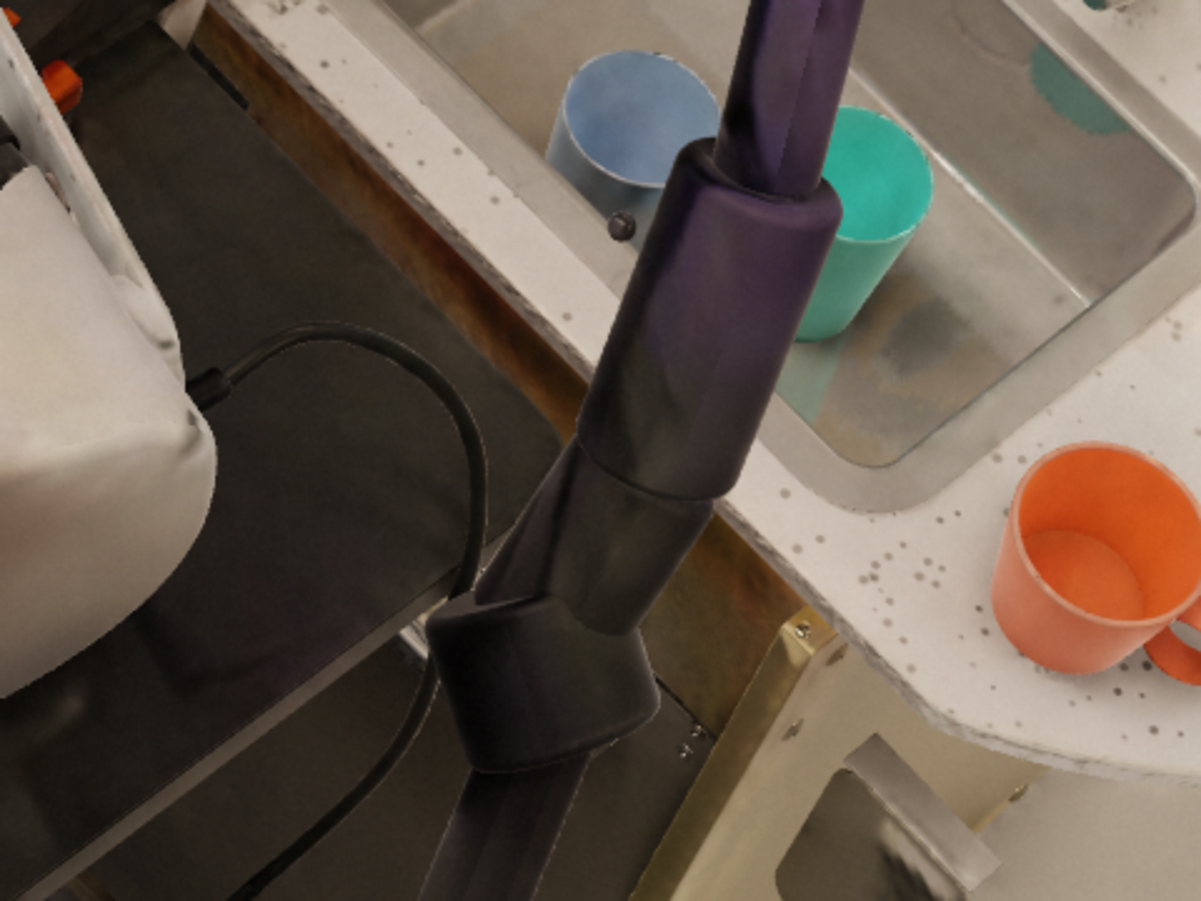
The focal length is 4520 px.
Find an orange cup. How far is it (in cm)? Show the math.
Position in the image: (1099, 594)
Opposite edges: (1112, 665), (1131, 448)
Size in pixels = √((1131 − 1112)² + (665 − 448)²) = 218 px
Actual size ≈ 6.0 cm
Depth = focal length × actual size / size in pixels = 4520 × 6.0 / 218 = 124.4 cm
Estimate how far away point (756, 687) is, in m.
1.286
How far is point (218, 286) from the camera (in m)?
1.085
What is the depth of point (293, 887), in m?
1.609
